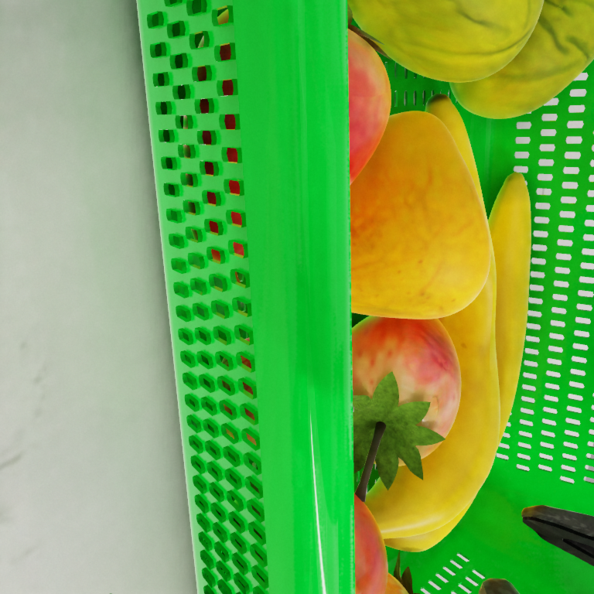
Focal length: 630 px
gripper aim correction toward the green plastic basket near <278, 179> (inches): left 0, then up 2
wrist cam up-down from the gripper axis to pixel <30, 54> (inches): up 3
end effector to pixel <69, 565> axial (inches): 3
pixel <480, 579> left-right relation to gripper: right
fingertips to pixel <480, 579> along approach axis (inches): 7
remaining stroke from the jaw tips to pixel <30, 54> (inches): 5
